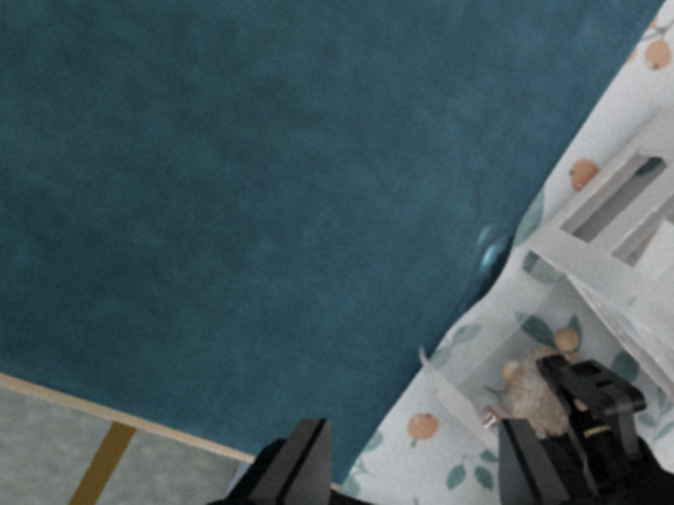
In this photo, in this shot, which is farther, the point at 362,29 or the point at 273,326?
the point at 273,326

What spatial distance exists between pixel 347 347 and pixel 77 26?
9.97 inches

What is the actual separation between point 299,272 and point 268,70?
0.430 ft

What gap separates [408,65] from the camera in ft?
0.95

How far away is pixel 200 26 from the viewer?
283 mm

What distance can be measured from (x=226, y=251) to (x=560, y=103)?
0.25m

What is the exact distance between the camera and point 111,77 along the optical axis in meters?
0.29

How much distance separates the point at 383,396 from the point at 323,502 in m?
0.25

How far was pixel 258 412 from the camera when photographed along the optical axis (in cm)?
36.0

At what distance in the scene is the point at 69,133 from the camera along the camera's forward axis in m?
0.30

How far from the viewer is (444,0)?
0.910ft

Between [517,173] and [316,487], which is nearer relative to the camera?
[316,487]

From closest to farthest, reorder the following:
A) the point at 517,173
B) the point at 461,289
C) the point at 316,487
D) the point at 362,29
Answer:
the point at 316,487 < the point at 362,29 < the point at 517,173 < the point at 461,289

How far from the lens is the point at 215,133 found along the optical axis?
0.30m

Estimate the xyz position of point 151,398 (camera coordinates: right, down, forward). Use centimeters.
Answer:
(-12.1, 9.9, 35.3)

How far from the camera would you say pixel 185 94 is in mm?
294

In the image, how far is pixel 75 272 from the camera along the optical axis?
32.5 centimetres

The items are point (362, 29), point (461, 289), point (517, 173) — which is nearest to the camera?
point (362, 29)

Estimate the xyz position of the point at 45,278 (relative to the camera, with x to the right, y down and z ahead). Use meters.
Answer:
(-0.172, 0.015, 0.326)

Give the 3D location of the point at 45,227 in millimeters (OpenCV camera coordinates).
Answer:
(-167, -16, 316)

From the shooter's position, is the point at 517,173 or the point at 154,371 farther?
the point at 154,371

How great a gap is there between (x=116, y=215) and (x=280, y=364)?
0.470 feet
